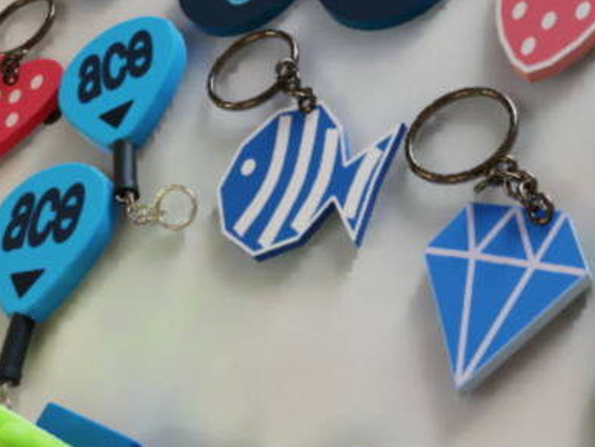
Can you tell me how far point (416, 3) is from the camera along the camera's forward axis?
29.9cm

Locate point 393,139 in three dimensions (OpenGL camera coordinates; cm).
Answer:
(2.4, 2.1, -27.8)

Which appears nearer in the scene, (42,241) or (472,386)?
(472,386)

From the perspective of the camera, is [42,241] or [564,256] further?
[42,241]

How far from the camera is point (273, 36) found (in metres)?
0.324

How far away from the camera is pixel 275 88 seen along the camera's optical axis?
0.309 metres

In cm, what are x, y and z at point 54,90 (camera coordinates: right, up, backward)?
(-7.7, 4.2, -35.7)

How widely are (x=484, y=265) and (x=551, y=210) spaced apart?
1.9cm

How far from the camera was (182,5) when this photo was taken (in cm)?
34.9

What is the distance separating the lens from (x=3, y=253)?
32.0 cm

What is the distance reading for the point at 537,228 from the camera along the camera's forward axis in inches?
9.50

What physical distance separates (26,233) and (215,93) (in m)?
0.067

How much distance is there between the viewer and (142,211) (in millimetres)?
309

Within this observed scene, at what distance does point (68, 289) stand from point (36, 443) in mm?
97

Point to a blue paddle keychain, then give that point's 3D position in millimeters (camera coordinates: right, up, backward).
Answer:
(43,248), at (-71, -7, -313)

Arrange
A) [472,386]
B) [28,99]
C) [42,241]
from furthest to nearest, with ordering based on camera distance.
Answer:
[28,99]
[42,241]
[472,386]

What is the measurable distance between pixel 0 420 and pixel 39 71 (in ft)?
0.548

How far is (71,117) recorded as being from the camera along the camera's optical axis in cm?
33.9
